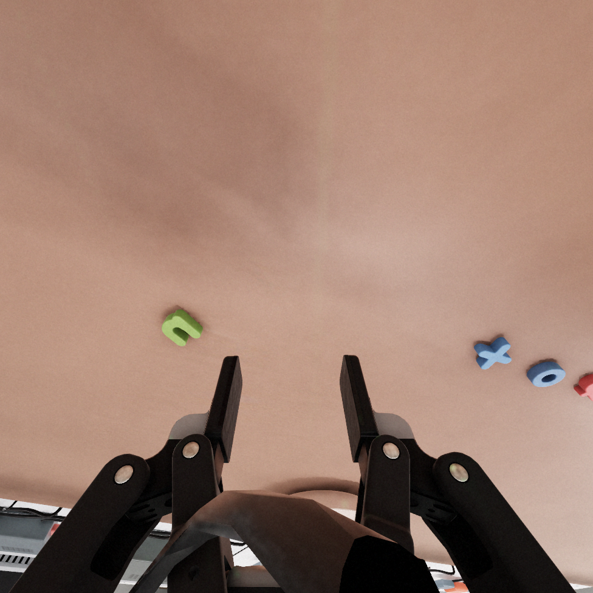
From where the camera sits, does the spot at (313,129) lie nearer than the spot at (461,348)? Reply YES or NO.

YES

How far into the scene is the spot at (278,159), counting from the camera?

14.6 cm

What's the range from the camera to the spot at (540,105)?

13.4 cm

